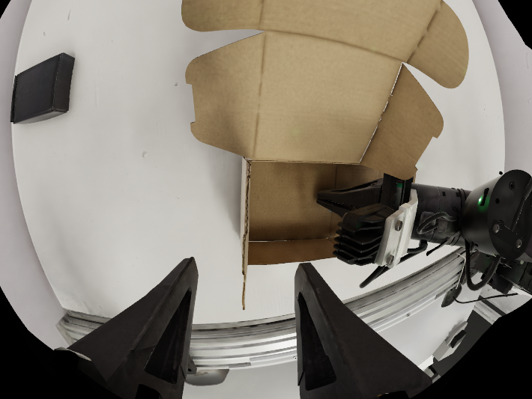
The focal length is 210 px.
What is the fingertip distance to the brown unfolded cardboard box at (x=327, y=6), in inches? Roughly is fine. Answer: about 6 inches
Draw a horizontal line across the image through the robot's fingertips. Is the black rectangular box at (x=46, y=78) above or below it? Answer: above
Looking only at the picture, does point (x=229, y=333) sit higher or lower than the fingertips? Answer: lower
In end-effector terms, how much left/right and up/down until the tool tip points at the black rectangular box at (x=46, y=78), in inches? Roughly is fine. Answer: left 11 inches / up 5 inches
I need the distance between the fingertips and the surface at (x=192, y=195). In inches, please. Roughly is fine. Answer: about 6 inches
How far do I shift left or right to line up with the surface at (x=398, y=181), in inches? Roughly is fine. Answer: right 5 inches
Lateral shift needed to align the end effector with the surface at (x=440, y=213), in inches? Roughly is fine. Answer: right 6 inches
